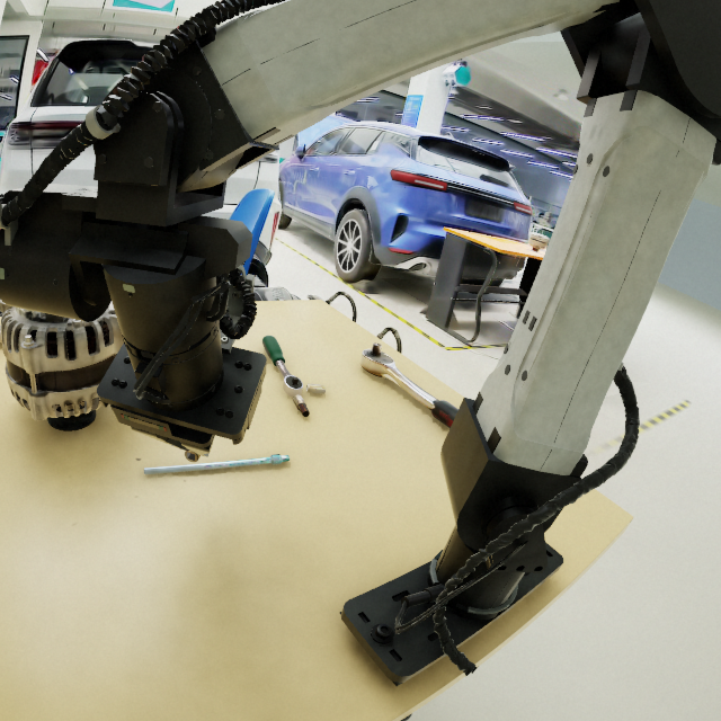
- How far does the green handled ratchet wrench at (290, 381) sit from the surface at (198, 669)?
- 15.3in
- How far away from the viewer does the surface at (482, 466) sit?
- 8.7in
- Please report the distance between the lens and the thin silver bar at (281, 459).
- 17.2in
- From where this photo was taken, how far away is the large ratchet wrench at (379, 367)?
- 25.8in
